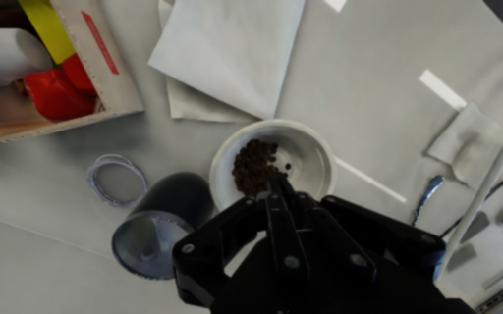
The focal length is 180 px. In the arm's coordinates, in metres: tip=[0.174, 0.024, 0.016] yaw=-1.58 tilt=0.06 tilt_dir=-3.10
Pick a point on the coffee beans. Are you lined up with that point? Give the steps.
Coffee beans: pixel (261, 168)
Going straight down, the gripper lands at: (266, 158)
Gap right in the image ≈ -0.006 m
Gap up in the image ≈ -0.016 m
Image right, in the arm's axes = (cos(yaw), sin(yaw)) = (cos(-1.58), sin(-1.58)) = (-0.009, -1.000)
Image up, in the arm's axes = (-sin(yaw), cos(yaw)) = (1.000, -0.009)
Move = gap right × image right + gap up × image up = -0.006 × (-0.009, -1.000) + (-0.016) × (1.000, -0.009) = (-0.016, 0.006) m
New position = tip + move = (0.174, 0.024) + (-0.016, 0.006) = (0.158, 0.030) m
Length of the move = √((-0.016)² + 0.006²) = 0.017 m
Lined up (within 0.02 m)? 0.017 < 0.02, so yes
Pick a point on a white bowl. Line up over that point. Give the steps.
White bowl: pixel (303, 156)
Going straight down, the gripper lands at: (266, 158)
Gap right in the image ≈ 0.054 m
Gap up in the image ≈ -0.001 m
Image right, in the arm's axes = (cos(yaw), sin(yaw)) = (cos(-1.58), sin(-1.58)) = (-0.009, -1.000)
Image up, in the arm's axes = (-sin(yaw), cos(yaw)) = (1.000, -0.009)
Move = gap right × image right + gap up × image up = 0.054 × (-0.009, -1.000) + (-0.001) × (1.000, -0.009) = (-0.001, -0.054) m
New position = tip + move = (0.174, 0.024) + (-0.001, -0.054) = (0.173, -0.030) m
Length of the move = √((-0.001)² + (-0.054)²) = 0.054 m
Lined up before the move (within 0.02 m)? 0.054 ≥ 0.02, so no
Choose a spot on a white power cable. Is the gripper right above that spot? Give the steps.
White power cable: pixel (459, 230)
Going straight down, the gripper lands at: (266, 158)
Gap right in the image ≈ 0.259 m
Gap up in the image ≈ -0.090 m
Image right, in the arm's axes = (cos(yaw), sin(yaw)) = (cos(-1.58), sin(-1.58)) = (-0.009, -1.000)
Image up, in the arm's axes = (-sin(yaw), cos(yaw)) = (1.000, -0.009)
Move = gap right × image right + gap up × image up = 0.259 × (-0.009, -1.000) + (-0.090) × (1.000, -0.009) = (-0.092, -0.258) m
New position = tip + move = (0.174, 0.024) + (-0.092, -0.258) = (0.082, -0.234) m
Length of the move = √((-0.092)² + (-0.258)²) = 0.274 m
Lined up (within 0.02 m)? 0.274 ≥ 0.02, so no
